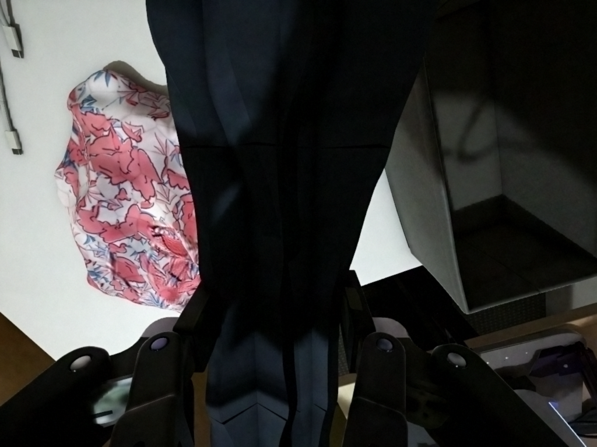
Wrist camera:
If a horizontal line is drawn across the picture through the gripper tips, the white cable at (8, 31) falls above it.
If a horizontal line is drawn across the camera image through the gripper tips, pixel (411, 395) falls below it.
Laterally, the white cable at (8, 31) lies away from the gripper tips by 11 inches left.
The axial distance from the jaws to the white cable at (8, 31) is 8 inches.
